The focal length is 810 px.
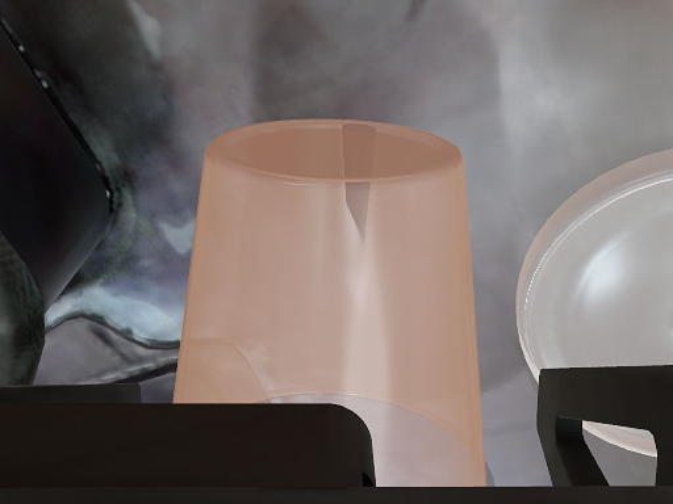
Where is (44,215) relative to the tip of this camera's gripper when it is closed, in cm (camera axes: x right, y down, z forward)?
(-7.7, -4.4, 2.8)

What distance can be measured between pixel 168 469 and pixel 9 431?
23 millimetres

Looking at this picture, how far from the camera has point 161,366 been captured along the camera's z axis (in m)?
0.277

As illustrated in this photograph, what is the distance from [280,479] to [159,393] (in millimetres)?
199

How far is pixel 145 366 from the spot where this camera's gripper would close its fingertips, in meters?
0.117

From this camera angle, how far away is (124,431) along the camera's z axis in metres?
0.099

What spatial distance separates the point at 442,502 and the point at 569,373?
8.7 cm

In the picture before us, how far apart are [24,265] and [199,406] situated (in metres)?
0.096

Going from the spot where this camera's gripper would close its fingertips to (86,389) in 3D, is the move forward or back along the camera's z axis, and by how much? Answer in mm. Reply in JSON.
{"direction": "back", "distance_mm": 38}

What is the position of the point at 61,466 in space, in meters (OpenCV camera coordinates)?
(-0.032, 0.025, 0.094)

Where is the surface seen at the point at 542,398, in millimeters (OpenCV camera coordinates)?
(45, 32, 179)

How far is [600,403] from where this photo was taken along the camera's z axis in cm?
14.3

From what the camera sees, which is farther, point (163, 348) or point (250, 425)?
point (163, 348)

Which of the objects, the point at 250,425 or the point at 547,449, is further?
the point at 547,449

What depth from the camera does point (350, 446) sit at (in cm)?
9.3

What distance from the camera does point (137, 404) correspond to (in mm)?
103

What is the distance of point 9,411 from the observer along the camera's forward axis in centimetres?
10.2

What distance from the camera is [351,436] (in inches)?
3.77

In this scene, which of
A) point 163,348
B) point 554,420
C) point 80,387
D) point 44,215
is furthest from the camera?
point 163,348

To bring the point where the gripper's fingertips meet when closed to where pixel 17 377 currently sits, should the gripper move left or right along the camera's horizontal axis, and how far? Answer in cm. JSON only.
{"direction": "left", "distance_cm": 7.1}

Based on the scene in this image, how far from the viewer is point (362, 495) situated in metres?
0.081

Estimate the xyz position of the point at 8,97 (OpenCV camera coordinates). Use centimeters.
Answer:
(-8.7, -4.1, 21.6)

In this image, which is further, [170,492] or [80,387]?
[80,387]

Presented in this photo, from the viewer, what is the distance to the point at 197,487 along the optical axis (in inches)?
3.23

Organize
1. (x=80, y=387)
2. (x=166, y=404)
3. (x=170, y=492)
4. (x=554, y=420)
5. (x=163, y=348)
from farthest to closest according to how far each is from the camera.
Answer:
(x=163, y=348), (x=554, y=420), (x=80, y=387), (x=166, y=404), (x=170, y=492)

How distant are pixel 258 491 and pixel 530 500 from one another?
0.088 ft
